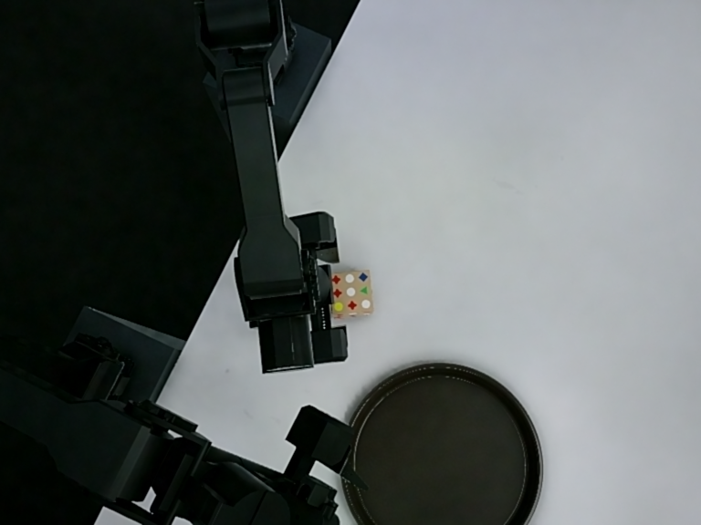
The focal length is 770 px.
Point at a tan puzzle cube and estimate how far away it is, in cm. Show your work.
Location: (353, 284)
Edge pixels: (348, 271), (353, 317)
Apparent span = √((353 − 348)² + (317 − 271)²) = 46 px
Physical span ≈ 6.3 cm
Depth = focal length × physical span ÷ apparent span = 770 × 6.3 ÷ 46 = 105.5 cm
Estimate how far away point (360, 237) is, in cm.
110.2
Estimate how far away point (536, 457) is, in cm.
103.2
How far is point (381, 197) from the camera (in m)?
1.11
